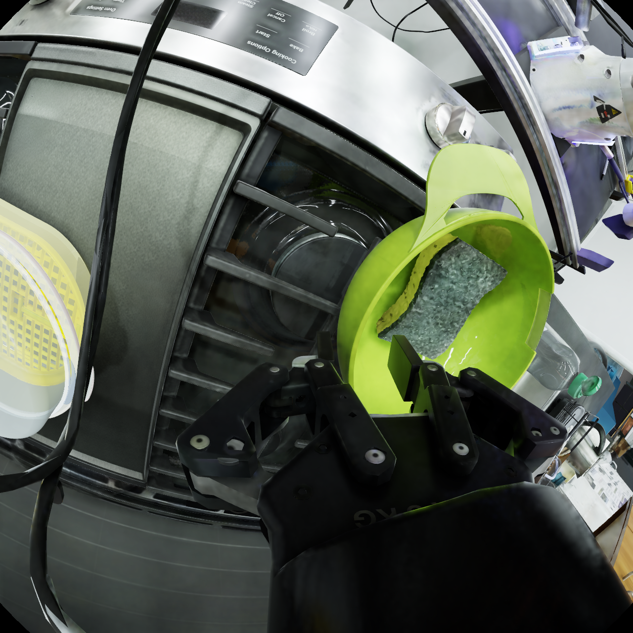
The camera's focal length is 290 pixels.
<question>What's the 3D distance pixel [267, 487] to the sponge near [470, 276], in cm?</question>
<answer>20.4 centimetres.</answer>
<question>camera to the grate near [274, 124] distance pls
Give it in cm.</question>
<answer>18.1 centimetres.</answer>
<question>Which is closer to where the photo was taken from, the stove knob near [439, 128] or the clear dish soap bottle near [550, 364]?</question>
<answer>The stove knob.</answer>
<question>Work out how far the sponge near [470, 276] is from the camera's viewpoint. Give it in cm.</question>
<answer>20.3 centimetres.</answer>
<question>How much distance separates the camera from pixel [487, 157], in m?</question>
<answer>0.134 metres.</answer>
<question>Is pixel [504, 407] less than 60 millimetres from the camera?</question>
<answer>No.</answer>
